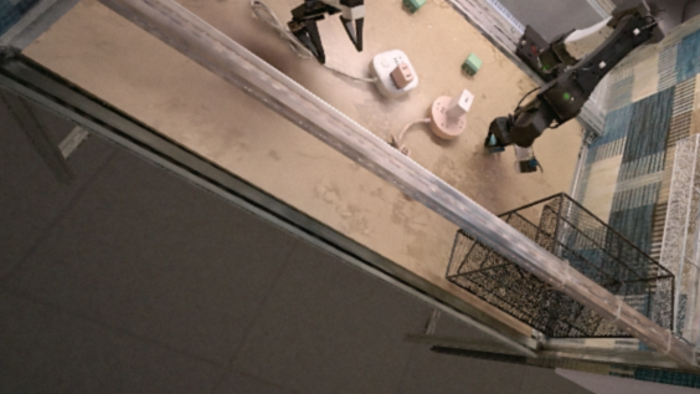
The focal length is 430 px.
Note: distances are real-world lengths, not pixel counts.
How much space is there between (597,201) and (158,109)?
1088 mm

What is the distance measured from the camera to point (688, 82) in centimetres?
102.7

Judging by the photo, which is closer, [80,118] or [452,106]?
[80,118]

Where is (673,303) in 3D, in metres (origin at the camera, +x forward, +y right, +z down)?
(0.656, 0.589, 0.195)

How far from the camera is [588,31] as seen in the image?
3.147ft

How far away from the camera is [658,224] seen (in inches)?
35.11

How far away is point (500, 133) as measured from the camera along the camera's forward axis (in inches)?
37.45

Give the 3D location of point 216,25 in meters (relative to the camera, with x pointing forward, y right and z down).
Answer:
(0.889, -0.225, -0.319)

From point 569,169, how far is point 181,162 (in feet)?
3.243

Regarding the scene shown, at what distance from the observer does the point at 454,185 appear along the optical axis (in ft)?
3.283

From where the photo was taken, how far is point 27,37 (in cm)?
83.0

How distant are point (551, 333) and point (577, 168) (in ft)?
2.001

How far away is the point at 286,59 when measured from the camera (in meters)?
0.922

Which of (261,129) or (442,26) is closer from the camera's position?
(261,129)

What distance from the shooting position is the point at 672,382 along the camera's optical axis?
0.697 metres

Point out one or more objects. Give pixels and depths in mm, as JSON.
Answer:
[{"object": "black mesh shelf rack", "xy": [474, 291], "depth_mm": 821}, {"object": "white square power strip", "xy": [396, 57], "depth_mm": 983}]

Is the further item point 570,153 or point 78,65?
point 570,153

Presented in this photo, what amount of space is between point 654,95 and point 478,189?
0.684 m
